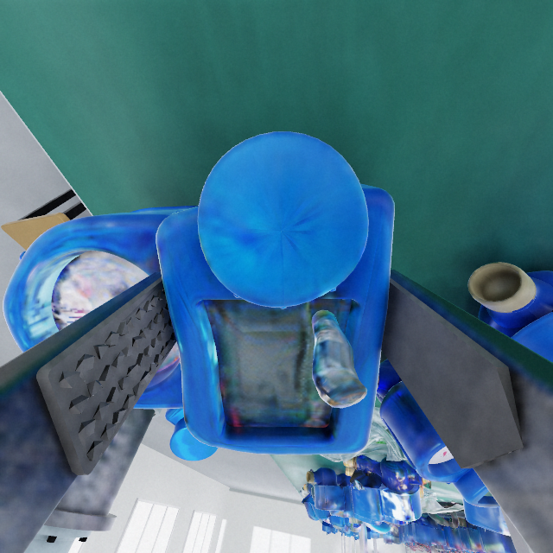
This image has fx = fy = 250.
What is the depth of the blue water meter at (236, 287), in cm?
8.6
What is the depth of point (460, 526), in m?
1.19
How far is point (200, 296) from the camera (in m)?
0.07
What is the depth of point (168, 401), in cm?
10.7
